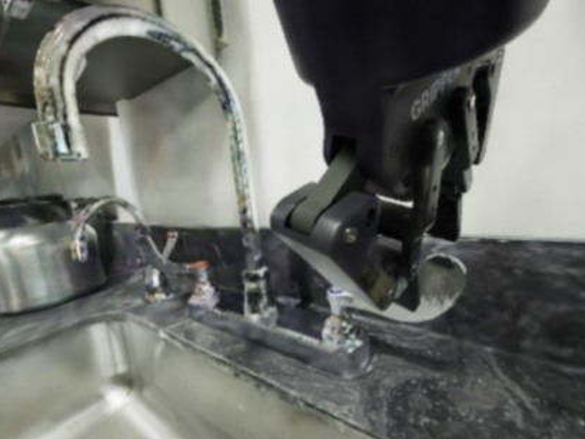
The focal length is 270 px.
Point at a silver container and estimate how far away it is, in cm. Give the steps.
Pixel: (25, 276)
Opposite edges: (21, 196), (47, 308)
Size in the image = √((47 - 21)² + (308 - 196)²) = 115 px
True size ≈ 18.0 cm
Distance from the camera = focal length · true size / size in the image = 270 · 18.0 / 115 = 42.3 cm
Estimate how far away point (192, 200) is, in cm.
47.1
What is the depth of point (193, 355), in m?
0.292
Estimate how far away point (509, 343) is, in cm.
22.0
